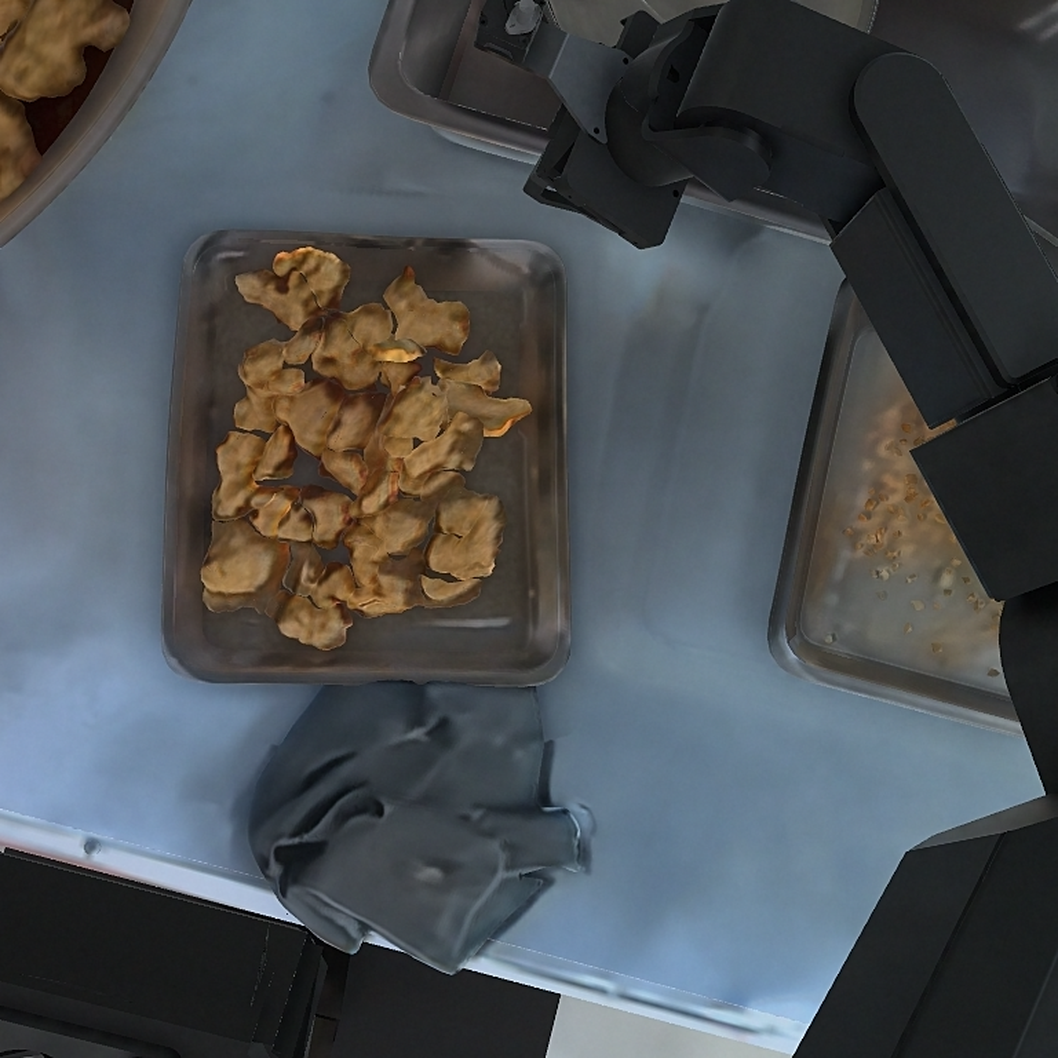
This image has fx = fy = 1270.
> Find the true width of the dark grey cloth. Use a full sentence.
The width of the dark grey cloth is about 201 mm.
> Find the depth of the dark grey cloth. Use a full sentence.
The scene depth at the dark grey cloth is 748 mm.
